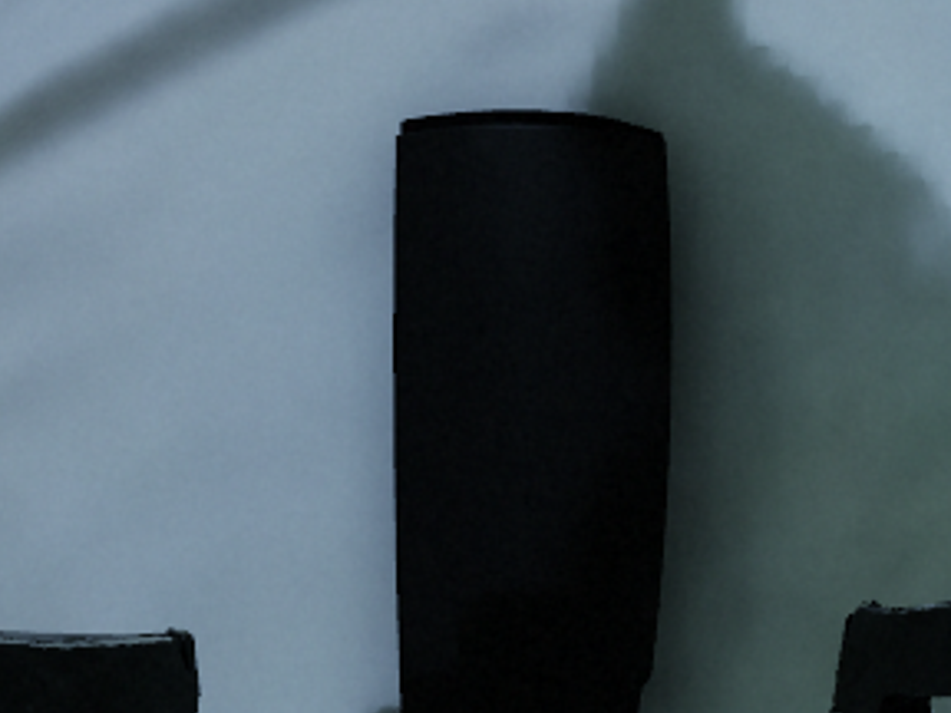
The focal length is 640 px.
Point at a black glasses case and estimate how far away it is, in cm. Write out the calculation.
Position in the image: (582, 414)
Edges: (392, 493), (667, 493)
Span in pixels = 667 - 392 = 275 px
True span ~ 5.0 cm
Distance = focal length * true span / span in pixels = 640 * 5.0 / 275 = 11.6 cm
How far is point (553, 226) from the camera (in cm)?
10.6
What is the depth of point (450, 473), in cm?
10.9
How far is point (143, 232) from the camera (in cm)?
14.9
